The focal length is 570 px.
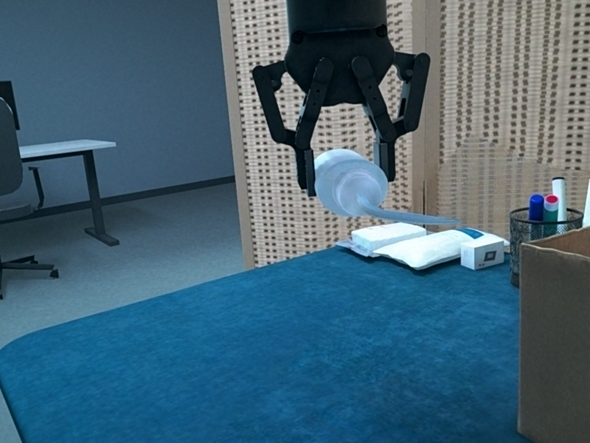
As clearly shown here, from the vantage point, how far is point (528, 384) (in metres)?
0.435

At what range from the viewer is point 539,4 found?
128.8 cm

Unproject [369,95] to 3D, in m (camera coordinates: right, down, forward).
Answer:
(0.056, -0.095, 0.432)

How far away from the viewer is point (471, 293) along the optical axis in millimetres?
745

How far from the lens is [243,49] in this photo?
4.975ft

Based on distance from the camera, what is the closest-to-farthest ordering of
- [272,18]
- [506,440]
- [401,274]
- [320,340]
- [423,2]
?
[506,440] → [320,340] → [401,274] → [423,2] → [272,18]

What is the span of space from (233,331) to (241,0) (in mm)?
1066

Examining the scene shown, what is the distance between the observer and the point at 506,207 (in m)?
1.409

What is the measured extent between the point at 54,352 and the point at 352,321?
0.350 meters

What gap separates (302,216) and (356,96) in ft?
3.689

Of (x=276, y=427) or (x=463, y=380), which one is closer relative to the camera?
(x=276, y=427)

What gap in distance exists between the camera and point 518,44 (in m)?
1.312

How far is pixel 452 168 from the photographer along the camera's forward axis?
139.3 centimetres

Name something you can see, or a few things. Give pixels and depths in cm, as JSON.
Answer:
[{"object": "small white box", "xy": [475, 252], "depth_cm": 82.4}, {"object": "black mesh pen holder", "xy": [513, 225], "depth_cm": 73.9}, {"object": "green marker", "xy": [548, 210], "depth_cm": 69.0}]

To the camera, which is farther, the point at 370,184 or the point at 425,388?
the point at 425,388

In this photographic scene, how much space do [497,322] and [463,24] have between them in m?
0.874

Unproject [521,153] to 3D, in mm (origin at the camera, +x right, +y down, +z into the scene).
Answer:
(541, -163, 1372)

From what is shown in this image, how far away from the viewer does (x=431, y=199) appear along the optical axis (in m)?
1.414
